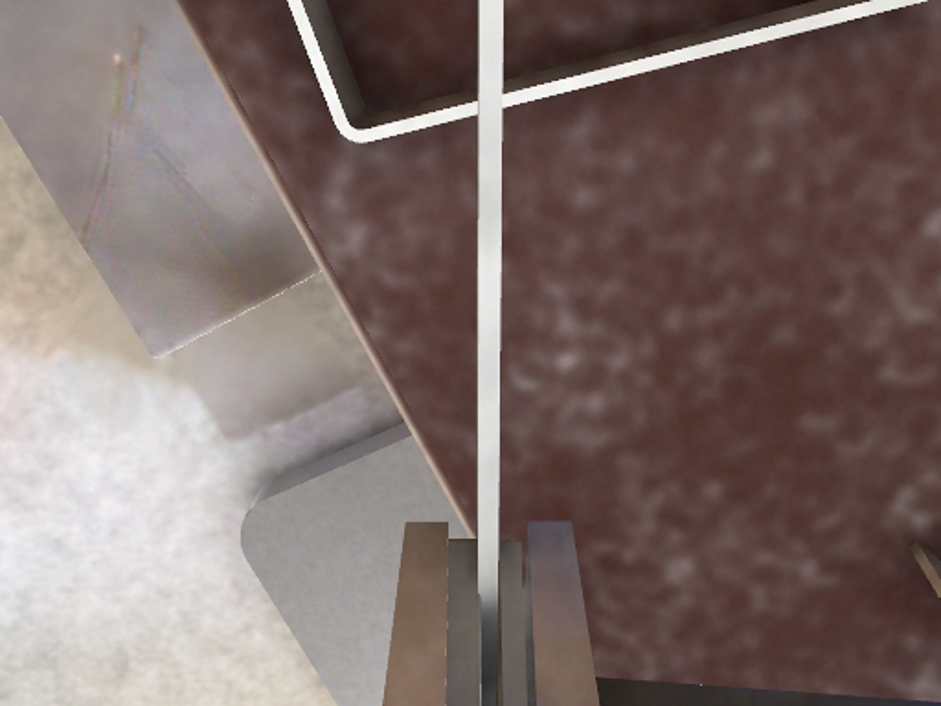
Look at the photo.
> does the gripper need to shift left to line up with the metal strip at (682,46)
Yes or no?
no
> fingertips to the metal strip at (682,46), forward component along the approach axis only?
81 millimetres
